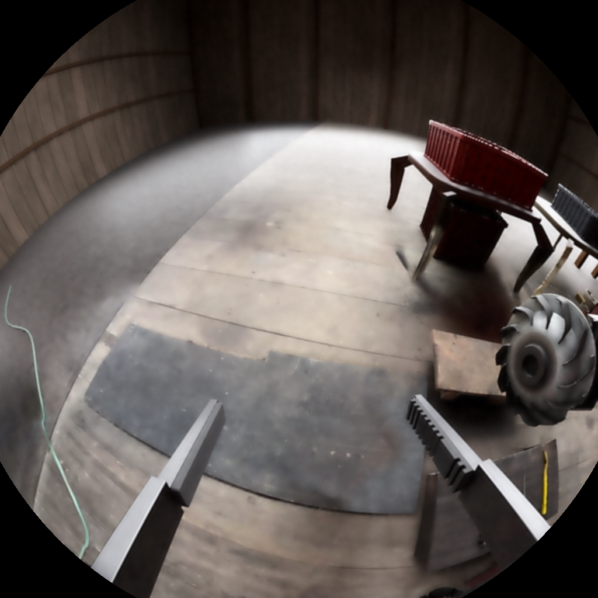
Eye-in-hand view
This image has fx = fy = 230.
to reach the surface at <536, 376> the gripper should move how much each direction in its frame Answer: 33.1 centimeters to the right, then 7.1 centimeters down, then 8.6 centimeters forward
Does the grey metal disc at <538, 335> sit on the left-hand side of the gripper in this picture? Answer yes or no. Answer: no
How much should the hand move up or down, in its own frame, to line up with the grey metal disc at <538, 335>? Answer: 1.5 centimeters down
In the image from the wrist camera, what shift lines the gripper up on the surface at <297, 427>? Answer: 1.3 centimeters to the left, then 29.4 centimeters down
